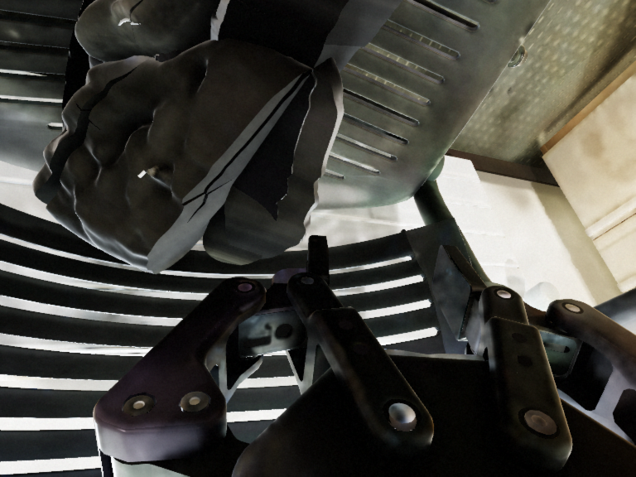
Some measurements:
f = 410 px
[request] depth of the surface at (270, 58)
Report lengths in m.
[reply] 0.22 meters
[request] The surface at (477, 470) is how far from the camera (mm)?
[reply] 72 millimeters
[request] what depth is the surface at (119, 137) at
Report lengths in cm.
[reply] 25 centimeters
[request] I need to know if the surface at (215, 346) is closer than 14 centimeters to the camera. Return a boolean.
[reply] True
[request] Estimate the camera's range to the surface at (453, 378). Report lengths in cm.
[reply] 9 centimeters
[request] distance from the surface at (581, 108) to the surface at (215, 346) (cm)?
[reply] 126 centimeters
